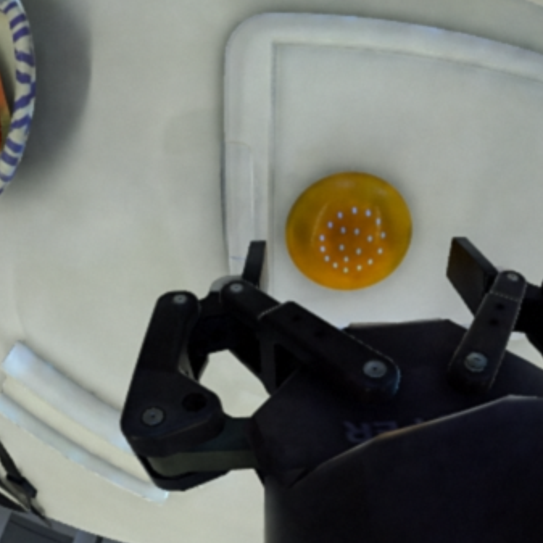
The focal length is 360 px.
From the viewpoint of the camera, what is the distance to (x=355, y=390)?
0.08m

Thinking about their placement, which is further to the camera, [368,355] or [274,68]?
[274,68]

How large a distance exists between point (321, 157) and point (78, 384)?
281 millimetres

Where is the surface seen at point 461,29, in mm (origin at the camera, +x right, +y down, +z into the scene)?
(99, -127, 143)

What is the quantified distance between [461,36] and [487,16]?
0.095 feet

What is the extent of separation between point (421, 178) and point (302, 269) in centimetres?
8.3

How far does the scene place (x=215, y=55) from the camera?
0.16 metres

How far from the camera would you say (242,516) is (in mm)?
401

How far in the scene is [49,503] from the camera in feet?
1.59

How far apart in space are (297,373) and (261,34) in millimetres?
149

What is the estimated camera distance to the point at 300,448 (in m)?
0.07

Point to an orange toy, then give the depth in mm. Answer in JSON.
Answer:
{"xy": [352, 244], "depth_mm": 181}

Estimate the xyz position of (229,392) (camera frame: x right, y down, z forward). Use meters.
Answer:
(-0.034, 0.095, 0.275)

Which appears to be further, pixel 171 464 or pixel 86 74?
pixel 86 74

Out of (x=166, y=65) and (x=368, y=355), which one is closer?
(x=368, y=355)

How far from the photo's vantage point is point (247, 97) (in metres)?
0.16

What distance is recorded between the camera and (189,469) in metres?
0.08

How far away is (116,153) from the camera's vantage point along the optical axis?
0.19 m
